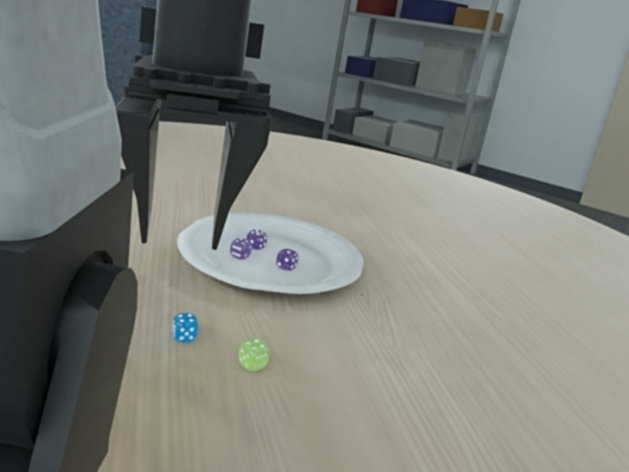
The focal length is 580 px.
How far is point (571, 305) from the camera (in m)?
0.496
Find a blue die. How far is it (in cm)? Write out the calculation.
Position in the image: (184, 322)
Opposite edges: (185, 313), (185, 342)
Apparent size = 342 − 313 = 29 px
Real size ≈ 1.8 cm
Depth = focal length × real size / apparent size = 580 × 1.8 / 29 = 36.0 cm
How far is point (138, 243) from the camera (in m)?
0.496
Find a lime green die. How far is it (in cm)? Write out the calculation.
Position in the image: (251, 354)
Opposite edges: (249, 339), (259, 369)
Apparent size = √((259 − 249)² + (369 − 339)²) = 32 px
Real size ≈ 1.8 cm
Depth = focal length × real size / apparent size = 580 × 1.8 / 32 = 32.6 cm
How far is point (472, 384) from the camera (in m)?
0.365
